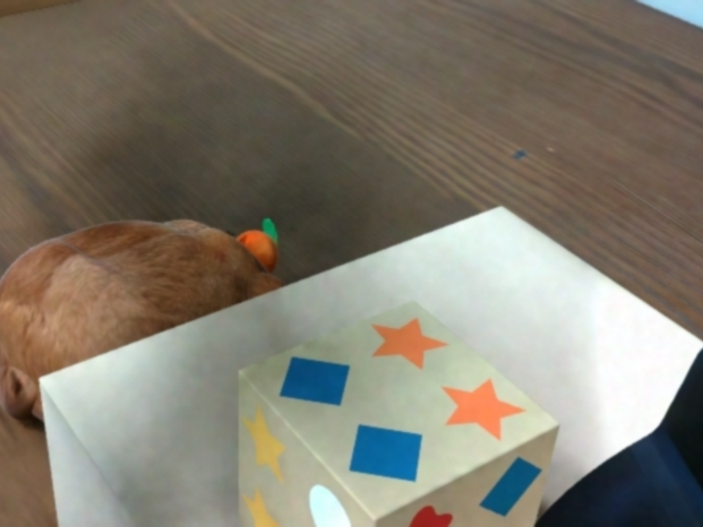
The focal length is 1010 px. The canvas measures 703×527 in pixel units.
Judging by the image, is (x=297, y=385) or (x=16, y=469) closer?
(x=297, y=385)

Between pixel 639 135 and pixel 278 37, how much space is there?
266 mm

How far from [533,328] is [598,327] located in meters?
0.021

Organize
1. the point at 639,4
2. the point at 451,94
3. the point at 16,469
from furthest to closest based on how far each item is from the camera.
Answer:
the point at 639,4, the point at 451,94, the point at 16,469

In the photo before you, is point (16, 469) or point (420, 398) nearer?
point (420, 398)

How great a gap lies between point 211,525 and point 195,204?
1.055 ft

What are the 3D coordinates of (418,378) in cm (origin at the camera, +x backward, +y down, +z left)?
(-22.0, 2.5, -1.5)

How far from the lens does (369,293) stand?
0.325m

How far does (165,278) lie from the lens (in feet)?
1.226

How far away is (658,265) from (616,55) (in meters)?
0.270

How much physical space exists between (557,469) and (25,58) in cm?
53.4

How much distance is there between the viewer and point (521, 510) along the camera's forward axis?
0.728 feet

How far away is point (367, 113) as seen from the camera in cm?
64.9

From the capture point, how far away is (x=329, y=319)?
0.313m

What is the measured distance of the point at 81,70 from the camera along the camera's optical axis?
0.673m

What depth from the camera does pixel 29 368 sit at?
37.1 cm

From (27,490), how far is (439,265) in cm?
17.9

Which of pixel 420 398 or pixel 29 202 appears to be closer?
pixel 420 398

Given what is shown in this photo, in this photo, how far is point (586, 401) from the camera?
291mm

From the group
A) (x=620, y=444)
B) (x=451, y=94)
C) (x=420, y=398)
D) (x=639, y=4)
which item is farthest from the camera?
(x=639, y=4)

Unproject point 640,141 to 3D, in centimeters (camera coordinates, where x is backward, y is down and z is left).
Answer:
(-64.2, -7.7, -18.2)

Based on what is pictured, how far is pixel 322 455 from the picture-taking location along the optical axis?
0.653ft

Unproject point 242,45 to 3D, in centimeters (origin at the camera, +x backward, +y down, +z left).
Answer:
(-72.3, -15.7, 7.9)
